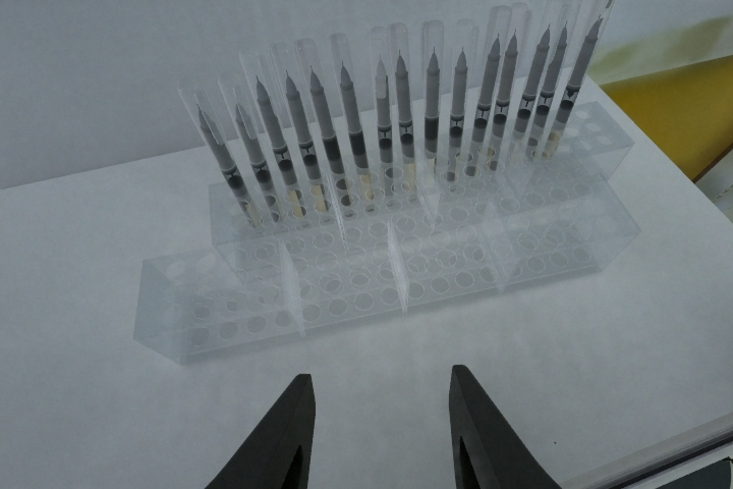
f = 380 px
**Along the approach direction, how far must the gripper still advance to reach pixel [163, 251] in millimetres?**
186

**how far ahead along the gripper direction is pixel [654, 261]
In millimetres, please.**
177

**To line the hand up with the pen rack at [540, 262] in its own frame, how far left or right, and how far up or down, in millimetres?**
114 right, 81 down

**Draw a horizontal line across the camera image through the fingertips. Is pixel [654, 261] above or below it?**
above

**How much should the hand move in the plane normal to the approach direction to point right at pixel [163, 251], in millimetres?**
174 left, 79 down

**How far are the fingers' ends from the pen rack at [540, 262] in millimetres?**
223

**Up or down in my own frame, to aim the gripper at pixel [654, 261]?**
down

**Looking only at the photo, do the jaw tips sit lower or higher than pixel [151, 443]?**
higher

